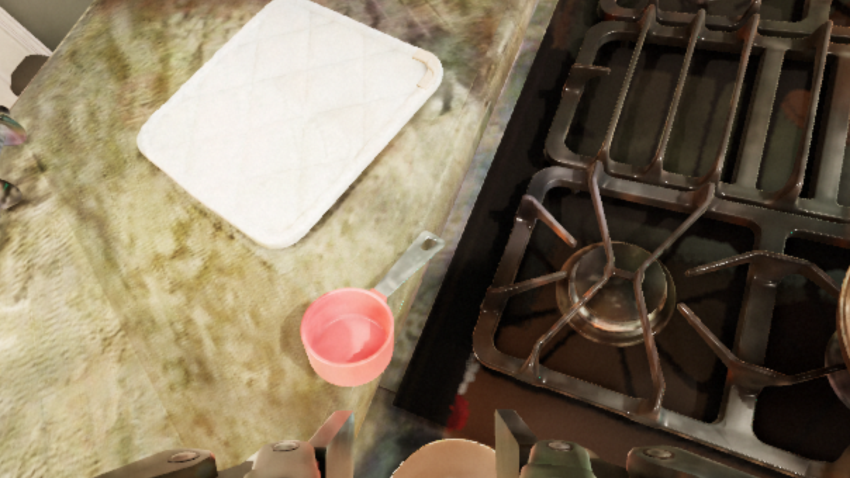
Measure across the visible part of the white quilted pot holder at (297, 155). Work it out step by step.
Physical span ≈ 20.3 cm
Opposite edges: (202, 203), (364, 24)
Span in pixels = √((364 − 202)² + (203 − 24)²) = 241 px
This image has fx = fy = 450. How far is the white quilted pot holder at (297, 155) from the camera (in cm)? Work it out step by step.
Depth = focal length × physical span ÷ span in pixels = 450 × 20.3 ÷ 241 = 37.9 cm
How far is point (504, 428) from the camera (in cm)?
12.2
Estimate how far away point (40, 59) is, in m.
1.318
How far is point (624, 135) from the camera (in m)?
0.501
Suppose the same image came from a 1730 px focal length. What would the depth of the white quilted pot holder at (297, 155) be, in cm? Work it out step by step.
Depth = focal length × physical span ÷ span in pixels = 1730 × 20.3 ÷ 241 = 145.7 cm
